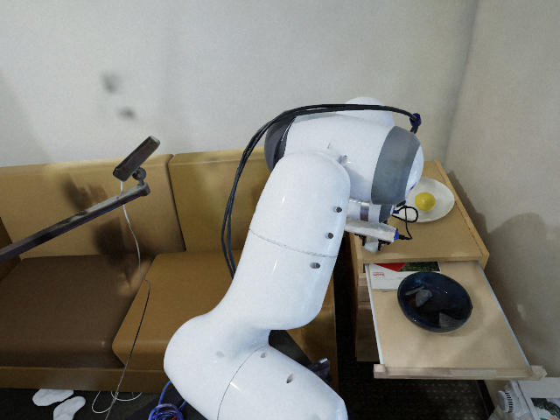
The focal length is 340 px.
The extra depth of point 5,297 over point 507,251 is 16.3 inches.
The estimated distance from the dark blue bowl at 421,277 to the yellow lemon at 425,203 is 11.6 inches.
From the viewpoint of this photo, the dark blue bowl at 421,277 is 38.9 inches away.
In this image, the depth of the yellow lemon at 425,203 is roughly 45.7 inches.
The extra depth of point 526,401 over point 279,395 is 18.4 inches.
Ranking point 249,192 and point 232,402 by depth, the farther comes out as point 249,192.
